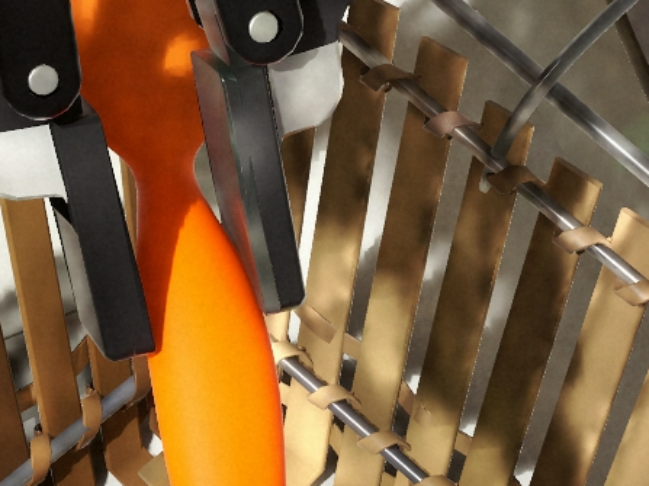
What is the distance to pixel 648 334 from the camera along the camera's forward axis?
67.0cm

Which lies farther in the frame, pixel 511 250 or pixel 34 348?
pixel 511 250

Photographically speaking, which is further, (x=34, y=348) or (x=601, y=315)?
(x=34, y=348)

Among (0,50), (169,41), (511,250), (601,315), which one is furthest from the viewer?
(511,250)

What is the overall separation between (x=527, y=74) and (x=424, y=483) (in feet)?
0.275

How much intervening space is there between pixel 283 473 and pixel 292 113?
53mm

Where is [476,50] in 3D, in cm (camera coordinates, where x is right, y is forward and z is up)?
(3.2, 70.5, 4.0)

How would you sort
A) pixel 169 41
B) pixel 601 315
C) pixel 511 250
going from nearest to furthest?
1. pixel 169 41
2. pixel 601 315
3. pixel 511 250

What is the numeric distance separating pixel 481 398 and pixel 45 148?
19.4 centimetres

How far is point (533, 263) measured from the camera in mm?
592

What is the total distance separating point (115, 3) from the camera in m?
0.535

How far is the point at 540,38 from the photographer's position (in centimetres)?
69.5

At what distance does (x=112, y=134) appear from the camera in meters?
0.523

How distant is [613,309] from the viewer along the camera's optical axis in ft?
1.915

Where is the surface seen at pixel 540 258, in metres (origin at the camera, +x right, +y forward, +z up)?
(0.038, 0.591, -0.003)

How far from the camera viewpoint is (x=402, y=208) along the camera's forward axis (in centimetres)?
60.9

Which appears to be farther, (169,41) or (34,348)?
(34,348)

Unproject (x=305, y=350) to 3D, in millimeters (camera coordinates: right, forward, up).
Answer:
(-4, 638, -20)

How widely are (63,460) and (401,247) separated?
0.259 ft

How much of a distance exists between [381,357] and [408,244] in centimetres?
2.6

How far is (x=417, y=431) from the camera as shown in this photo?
626 mm

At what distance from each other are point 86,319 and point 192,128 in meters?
0.037

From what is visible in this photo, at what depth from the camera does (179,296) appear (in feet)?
1.640
